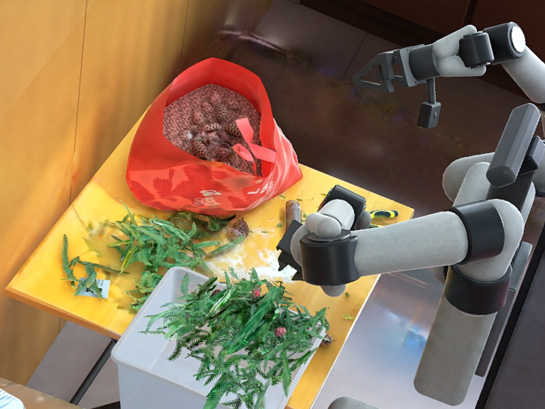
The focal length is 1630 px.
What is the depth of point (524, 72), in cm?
281.1
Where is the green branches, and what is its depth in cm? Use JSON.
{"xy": [260, 318], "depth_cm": 270.2}
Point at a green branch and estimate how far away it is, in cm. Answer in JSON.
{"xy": [185, 238], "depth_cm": 311.3}
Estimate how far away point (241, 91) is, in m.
3.347
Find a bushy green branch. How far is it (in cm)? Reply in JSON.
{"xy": [157, 278], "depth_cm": 304.0}
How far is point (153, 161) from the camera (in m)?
3.114
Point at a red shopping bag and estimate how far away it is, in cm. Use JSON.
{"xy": [214, 182], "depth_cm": 309.2}
